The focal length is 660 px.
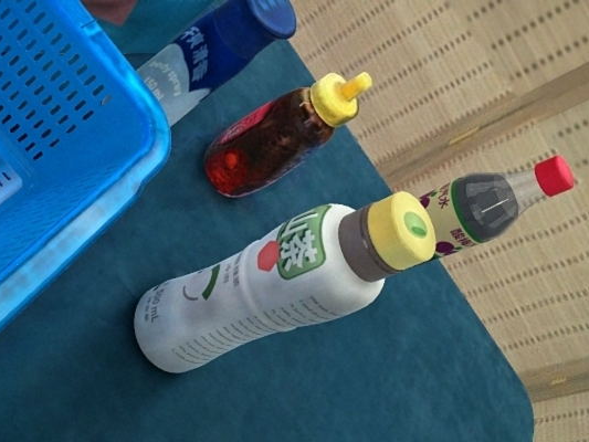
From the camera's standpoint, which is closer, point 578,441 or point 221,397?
point 221,397

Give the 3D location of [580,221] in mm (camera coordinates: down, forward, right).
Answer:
(1, 1149, 491)

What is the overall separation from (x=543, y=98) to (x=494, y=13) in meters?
0.162

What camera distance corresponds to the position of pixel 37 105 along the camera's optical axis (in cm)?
41.9

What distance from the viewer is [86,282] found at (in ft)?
1.488

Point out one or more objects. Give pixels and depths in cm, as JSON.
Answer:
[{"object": "brown syrup bottle", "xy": [262, 162], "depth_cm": 54.6}, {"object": "soda bottle", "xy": [488, 206], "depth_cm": 56.4}, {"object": "blue basket", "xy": [98, 158], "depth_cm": 41.8}, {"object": "white drink bottle", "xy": [321, 283], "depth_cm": 36.4}]

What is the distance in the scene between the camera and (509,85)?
1130 mm

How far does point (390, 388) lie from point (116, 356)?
32.3 cm

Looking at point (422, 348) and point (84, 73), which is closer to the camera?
point (84, 73)

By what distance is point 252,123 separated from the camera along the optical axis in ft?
1.783

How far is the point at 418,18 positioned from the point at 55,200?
3.015ft

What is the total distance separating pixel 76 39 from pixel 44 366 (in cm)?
20.3

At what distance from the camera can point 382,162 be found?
4.252ft

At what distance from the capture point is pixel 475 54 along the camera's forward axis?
3.731 ft

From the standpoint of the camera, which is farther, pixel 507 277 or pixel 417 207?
pixel 507 277

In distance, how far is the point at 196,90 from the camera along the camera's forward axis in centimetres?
46.9

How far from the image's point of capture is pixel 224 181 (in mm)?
572

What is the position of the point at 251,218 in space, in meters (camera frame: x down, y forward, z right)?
(-0.003, 0.609, -0.040)
